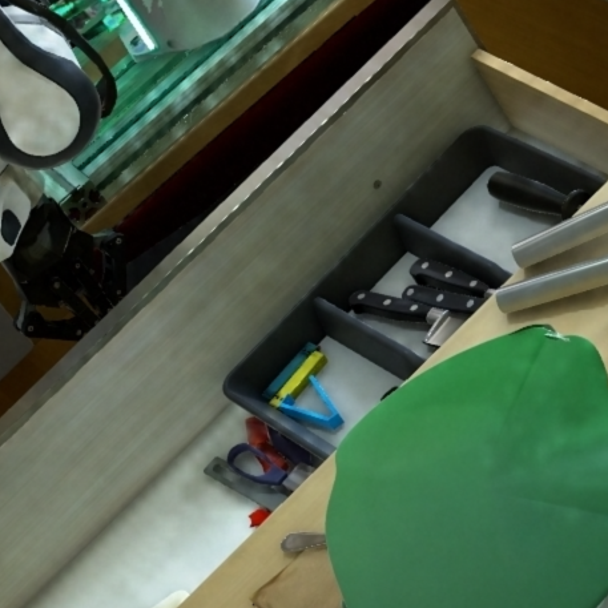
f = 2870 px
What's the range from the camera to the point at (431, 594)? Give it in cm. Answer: 173
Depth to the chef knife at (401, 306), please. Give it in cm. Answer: 252
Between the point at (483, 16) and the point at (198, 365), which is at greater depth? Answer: point at (483, 16)
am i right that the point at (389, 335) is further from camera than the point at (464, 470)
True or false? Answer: true
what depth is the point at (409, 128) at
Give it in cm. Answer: 258
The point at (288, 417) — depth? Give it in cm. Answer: 252
